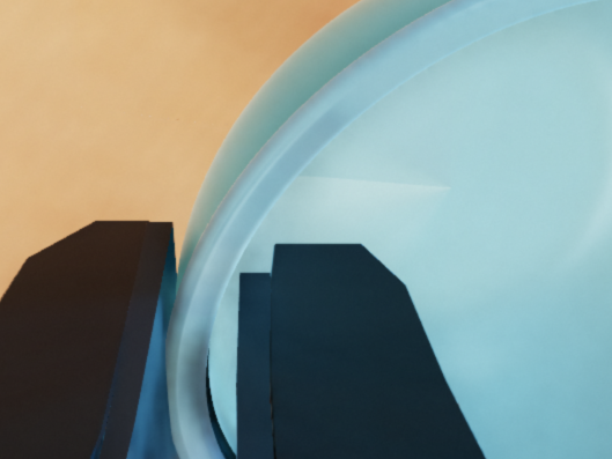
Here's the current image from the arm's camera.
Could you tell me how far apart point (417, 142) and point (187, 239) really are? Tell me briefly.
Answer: It comes to 31 mm.
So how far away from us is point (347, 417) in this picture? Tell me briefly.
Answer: I'd say 78 mm.
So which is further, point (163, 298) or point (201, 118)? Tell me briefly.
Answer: Point (201, 118) lies farther out.
